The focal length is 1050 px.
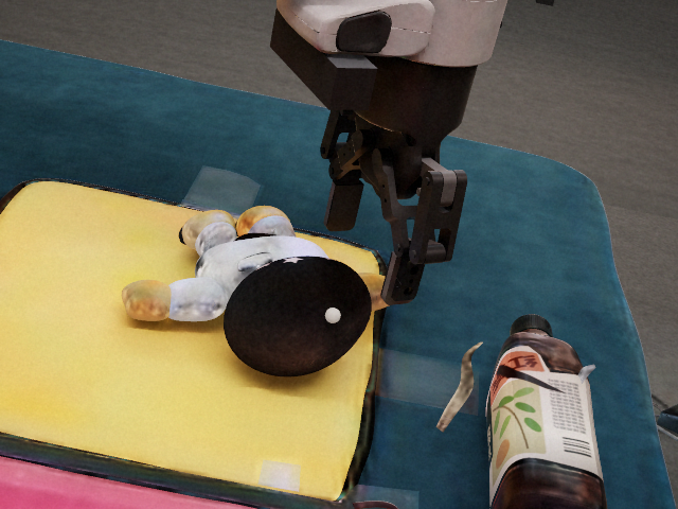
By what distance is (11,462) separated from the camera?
560mm

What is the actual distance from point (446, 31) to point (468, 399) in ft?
0.789

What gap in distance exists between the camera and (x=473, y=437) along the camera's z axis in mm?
651

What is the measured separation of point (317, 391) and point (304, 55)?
0.682 ft

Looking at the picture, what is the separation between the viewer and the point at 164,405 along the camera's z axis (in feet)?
2.037

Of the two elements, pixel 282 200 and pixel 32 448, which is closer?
pixel 32 448

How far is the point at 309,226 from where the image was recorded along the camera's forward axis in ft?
2.762

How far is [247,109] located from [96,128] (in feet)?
0.518

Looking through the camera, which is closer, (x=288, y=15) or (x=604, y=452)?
(x=288, y=15)

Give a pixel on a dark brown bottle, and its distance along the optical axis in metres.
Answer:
[548, 467], 0.552 metres

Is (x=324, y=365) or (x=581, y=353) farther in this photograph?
(x=581, y=353)

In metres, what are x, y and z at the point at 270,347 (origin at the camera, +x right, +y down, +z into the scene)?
(-0.040, 0.055, 0.618)

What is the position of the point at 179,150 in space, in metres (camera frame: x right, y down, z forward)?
(-0.140, -0.091, 0.917)

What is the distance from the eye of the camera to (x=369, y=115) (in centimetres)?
63.0

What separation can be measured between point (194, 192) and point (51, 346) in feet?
0.789

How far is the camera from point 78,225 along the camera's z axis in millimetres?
776

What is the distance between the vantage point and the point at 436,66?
1.990 ft

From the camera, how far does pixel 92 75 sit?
1.021m
